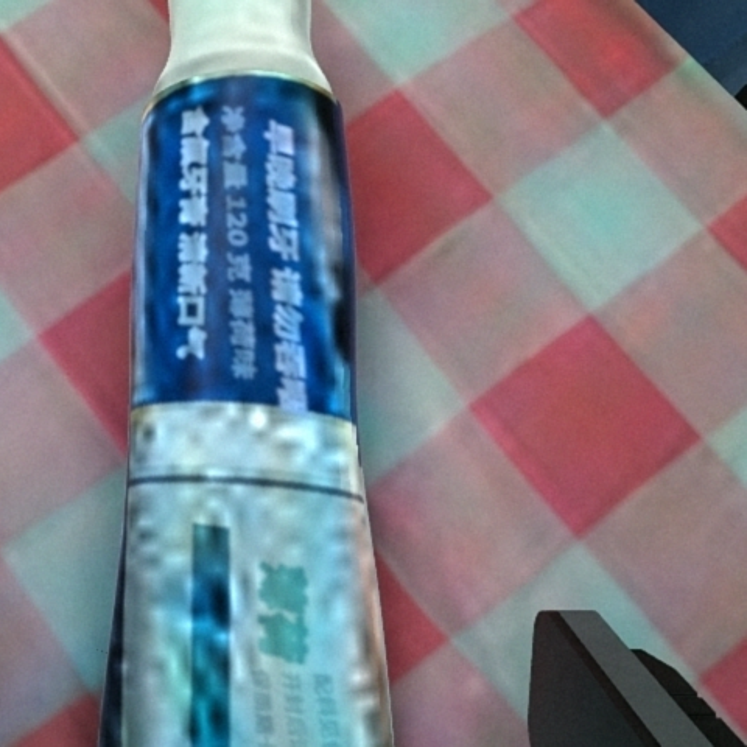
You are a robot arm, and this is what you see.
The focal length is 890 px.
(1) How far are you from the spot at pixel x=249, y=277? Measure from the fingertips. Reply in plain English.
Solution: Straight-line range from the fingertips to the spot at pixel x=249, y=277: 57 millimetres.
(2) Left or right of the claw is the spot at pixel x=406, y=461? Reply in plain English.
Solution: In this image, the spot at pixel x=406, y=461 sits on the gripper's right.
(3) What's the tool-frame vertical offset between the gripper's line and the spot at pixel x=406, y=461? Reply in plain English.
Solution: Viewed through the wrist-mounted camera, the spot at pixel x=406, y=461 is displaced vertically from the gripper's boresight by 15 millimetres up.
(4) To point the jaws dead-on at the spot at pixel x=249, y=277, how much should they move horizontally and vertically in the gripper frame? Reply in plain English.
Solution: In the gripper's frame, pointing the fingers straight at the spot at pixel x=249, y=277 calls for a shift of 1 millimetre left and 51 millimetres up.
